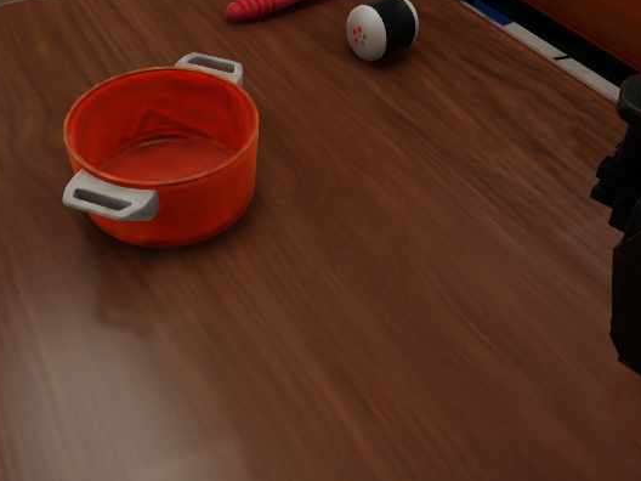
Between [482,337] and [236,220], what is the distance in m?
0.117

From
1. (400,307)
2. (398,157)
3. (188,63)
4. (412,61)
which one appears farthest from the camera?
(412,61)

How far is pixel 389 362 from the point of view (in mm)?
270

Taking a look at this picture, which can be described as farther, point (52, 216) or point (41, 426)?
point (52, 216)

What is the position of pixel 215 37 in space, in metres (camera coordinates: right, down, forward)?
(-0.066, -0.129, 0.425)

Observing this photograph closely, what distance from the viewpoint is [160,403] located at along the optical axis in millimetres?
250

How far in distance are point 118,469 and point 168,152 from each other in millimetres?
165

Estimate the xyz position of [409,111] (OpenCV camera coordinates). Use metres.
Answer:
(0.050, -0.072, 0.385)

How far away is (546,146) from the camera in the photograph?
371 millimetres

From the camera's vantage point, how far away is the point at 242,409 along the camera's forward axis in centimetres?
25.1

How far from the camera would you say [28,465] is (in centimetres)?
23.0

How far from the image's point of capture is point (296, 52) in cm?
41.9

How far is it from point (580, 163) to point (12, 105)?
0.999 feet

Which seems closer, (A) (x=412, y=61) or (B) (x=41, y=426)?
(B) (x=41, y=426)

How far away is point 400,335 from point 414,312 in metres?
0.014

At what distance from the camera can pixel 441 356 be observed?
27.4cm

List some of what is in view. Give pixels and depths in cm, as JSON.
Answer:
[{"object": "orange container", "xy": [198, 129], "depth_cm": 34.7}]

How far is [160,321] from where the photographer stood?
0.275 meters
